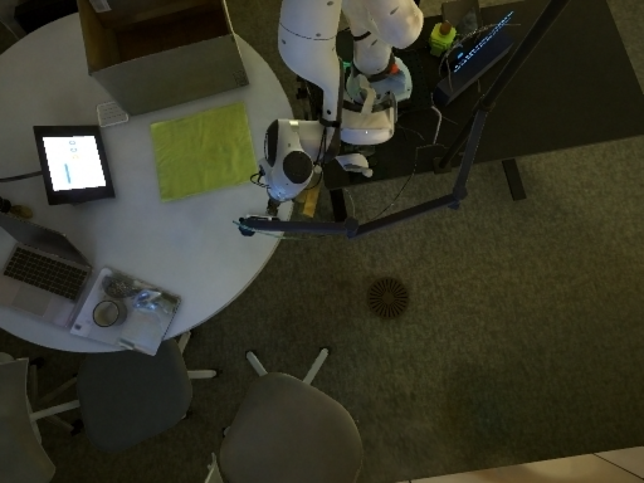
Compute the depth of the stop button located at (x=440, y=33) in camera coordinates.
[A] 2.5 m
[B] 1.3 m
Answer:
B
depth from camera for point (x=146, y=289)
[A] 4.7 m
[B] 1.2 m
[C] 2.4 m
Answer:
B
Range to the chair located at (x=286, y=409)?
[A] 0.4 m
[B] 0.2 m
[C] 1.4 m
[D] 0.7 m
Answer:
C
